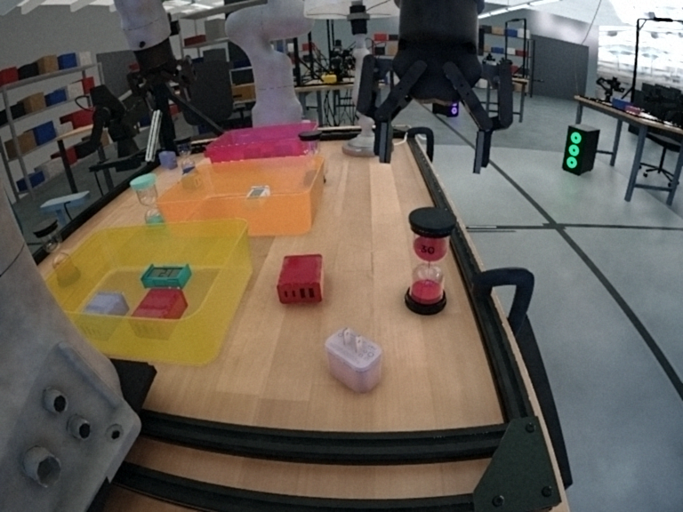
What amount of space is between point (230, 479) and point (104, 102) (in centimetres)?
114.4

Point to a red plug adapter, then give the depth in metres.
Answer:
[306,283], 0.359 metres

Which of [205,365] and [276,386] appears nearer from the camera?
[276,386]

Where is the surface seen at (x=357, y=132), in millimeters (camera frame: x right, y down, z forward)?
(47, -353, 951)

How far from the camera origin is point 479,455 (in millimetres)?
209

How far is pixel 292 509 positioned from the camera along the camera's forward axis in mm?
180

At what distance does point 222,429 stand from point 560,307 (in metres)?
1.619

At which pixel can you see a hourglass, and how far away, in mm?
[434,220], 306 mm

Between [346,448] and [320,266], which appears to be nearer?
[346,448]

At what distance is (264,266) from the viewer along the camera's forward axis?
17.47 inches

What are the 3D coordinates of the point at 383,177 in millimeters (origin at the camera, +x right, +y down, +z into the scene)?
(85, -157, 684)

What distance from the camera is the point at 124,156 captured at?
3.368ft

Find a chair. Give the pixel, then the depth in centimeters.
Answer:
[60, 202], 96.9 centimeters

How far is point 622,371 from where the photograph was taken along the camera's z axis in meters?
1.035

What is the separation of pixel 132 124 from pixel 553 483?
1.358 metres

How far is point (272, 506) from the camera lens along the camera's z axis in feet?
0.597

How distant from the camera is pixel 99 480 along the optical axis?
158 mm

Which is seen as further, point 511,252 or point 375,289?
point 511,252

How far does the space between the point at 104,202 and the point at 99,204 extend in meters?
0.025

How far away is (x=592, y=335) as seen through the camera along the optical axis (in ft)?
4.014
